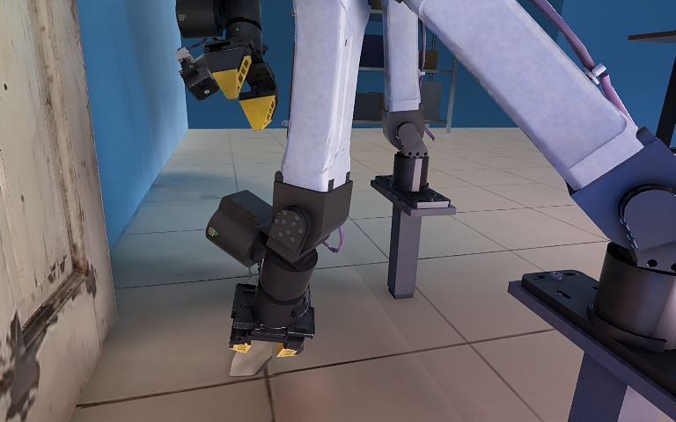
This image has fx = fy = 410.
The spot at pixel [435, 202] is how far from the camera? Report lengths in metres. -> 0.660 meters.
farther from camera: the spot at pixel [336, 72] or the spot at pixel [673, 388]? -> The spot at pixel [336, 72].
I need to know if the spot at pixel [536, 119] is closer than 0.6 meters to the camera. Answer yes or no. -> Yes.
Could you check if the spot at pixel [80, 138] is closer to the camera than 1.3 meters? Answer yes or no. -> Yes.
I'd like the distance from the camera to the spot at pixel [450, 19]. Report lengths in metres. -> 0.301 meters.
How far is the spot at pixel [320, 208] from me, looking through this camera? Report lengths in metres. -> 0.384 meters.
